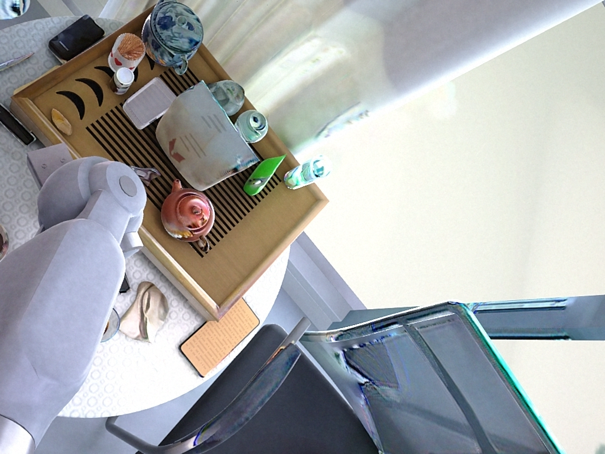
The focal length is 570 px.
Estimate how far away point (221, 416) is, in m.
1.026
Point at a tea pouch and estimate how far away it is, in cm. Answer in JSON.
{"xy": [192, 123], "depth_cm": 85.5}
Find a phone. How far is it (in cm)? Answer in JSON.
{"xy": [211, 340], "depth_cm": 100.7}
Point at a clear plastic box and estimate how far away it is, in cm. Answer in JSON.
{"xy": [153, 107], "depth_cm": 93.5}
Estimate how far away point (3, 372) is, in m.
0.364
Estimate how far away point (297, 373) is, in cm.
135.4
